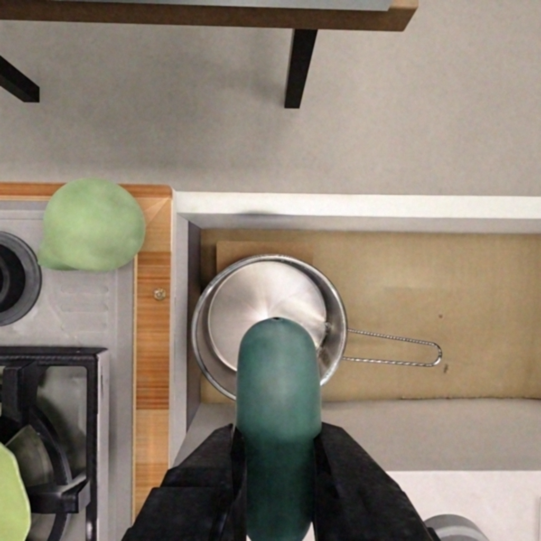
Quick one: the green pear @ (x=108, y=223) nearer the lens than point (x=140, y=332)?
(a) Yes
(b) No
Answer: (a) Yes
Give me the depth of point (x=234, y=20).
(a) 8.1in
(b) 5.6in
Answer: (a) 8.1in
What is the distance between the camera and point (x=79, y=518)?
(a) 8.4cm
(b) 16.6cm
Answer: (b) 16.6cm
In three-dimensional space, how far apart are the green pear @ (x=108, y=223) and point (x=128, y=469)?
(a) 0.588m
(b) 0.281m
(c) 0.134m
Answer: (c) 0.134m
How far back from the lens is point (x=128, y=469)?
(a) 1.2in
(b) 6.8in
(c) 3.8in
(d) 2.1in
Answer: (b) 6.8in
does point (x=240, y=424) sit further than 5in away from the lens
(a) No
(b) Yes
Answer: (a) No
